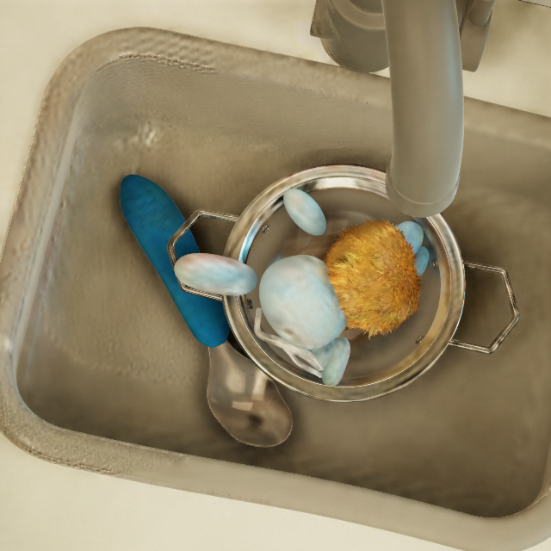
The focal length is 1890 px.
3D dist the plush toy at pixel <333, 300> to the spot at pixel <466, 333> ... 80 mm
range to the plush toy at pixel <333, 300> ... 769 mm
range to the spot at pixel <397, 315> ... 777 mm
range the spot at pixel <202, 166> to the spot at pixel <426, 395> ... 141 mm
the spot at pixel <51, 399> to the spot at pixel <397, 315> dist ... 153 mm
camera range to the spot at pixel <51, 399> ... 806 mm
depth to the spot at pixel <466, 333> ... 820 mm
